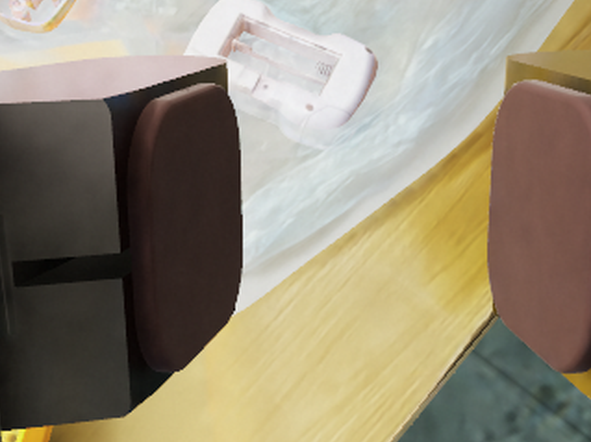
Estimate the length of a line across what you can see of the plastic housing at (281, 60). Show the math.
True size ~ 8.5 cm
Edge pixels: (202, 20), (362, 101)
Apparent size = sqrt((362 - 202)**2 + (101 - 20)**2) = 179 px
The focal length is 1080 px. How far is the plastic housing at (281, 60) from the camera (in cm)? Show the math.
Depth = focal length * true size / apparent size = 1080 * 8.5 / 179 = 51.3 cm
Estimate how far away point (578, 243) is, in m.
0.11
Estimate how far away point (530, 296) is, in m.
0.12
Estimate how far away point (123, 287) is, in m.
0.11
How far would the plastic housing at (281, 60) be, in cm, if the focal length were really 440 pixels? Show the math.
Depth = focal length * true size / apparent size = 440 * 8.5 / 179 = 20.9 cm
